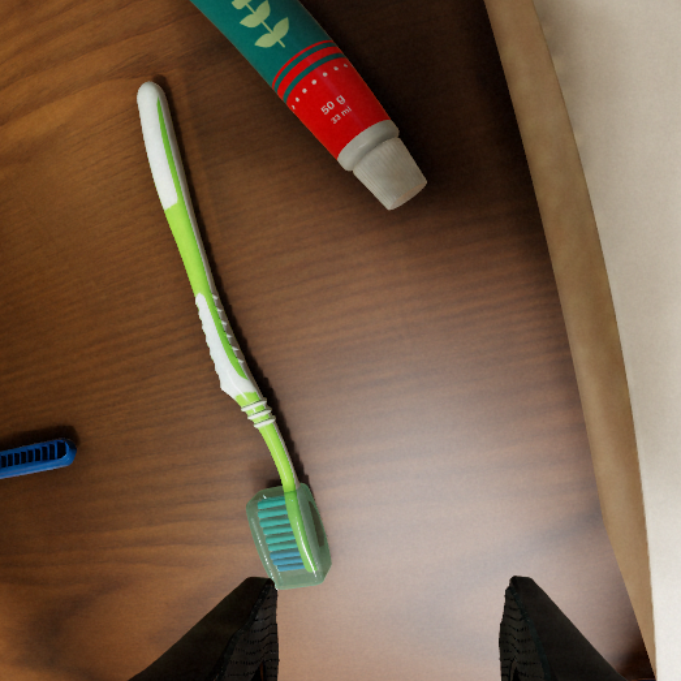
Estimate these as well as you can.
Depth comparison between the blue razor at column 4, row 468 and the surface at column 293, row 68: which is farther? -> blue razor at column 4, row 468
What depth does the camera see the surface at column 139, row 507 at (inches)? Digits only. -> 9.7
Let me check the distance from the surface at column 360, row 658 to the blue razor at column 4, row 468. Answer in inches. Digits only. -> 6.8
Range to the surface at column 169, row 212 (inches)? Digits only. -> 8.3
